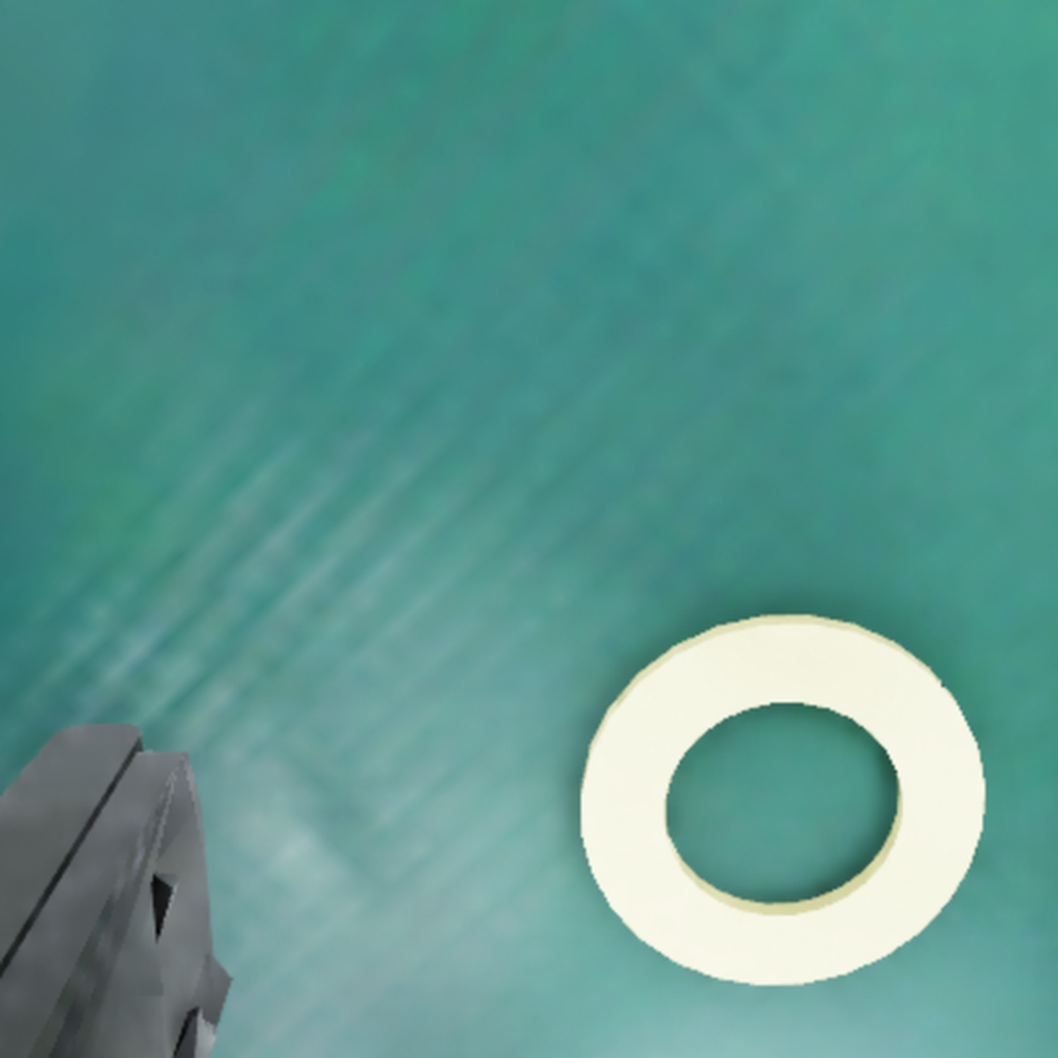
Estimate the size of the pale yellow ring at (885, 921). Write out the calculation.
Physical size ~ 2.4 cm
Edge pixels: (580, 815), (984, 784)
Apparent size = sqrt((984 - 580)**2 + (815 - 784)**2) = 405 px
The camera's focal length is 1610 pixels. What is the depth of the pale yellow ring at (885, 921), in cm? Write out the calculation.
Distance from the camera = focal length * physical size / apparent size = 1610 * 2.4 / 405 = 9.5 cm
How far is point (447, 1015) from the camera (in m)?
0.099
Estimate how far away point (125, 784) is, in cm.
6.6
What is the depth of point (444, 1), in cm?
8.0
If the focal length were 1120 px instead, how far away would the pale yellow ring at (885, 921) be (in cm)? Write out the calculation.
Distance from the camera = focal length * physical size / apparent size = 1120 * 2.4 / 405 = 6.6 cm
